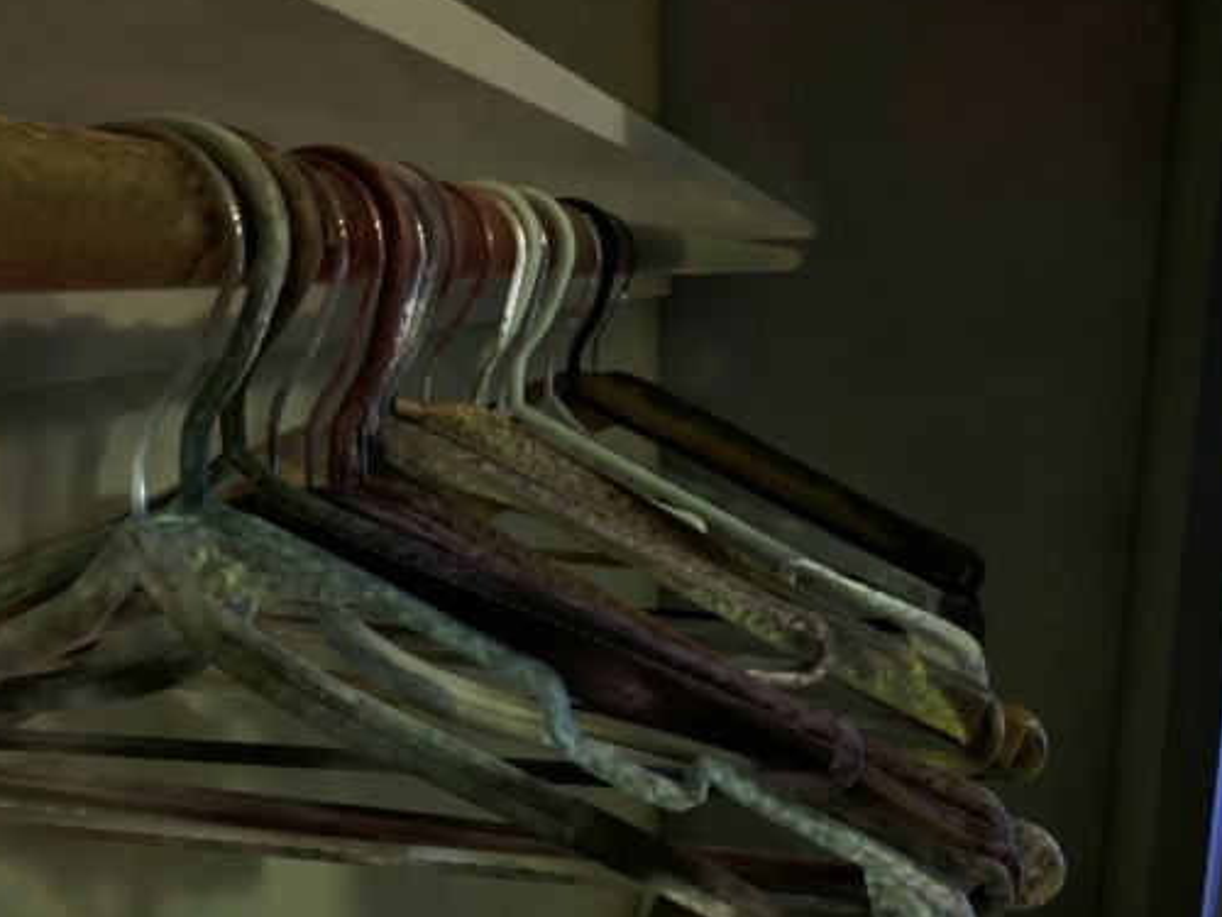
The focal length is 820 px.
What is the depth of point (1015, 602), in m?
1.331
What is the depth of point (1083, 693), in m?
1.320
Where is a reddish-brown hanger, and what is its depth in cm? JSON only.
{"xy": [358, 387], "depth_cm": 25.4}
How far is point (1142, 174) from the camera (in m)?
1.192
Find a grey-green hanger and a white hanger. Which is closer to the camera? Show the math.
Grey-green hanger: at (226, 558), depth: about 21.1 cm
White hanger: at (920, 632), depth: about 32.3 cm
Comparison: 21.1 < 32.3
Closer to the camera: grey-green hanger
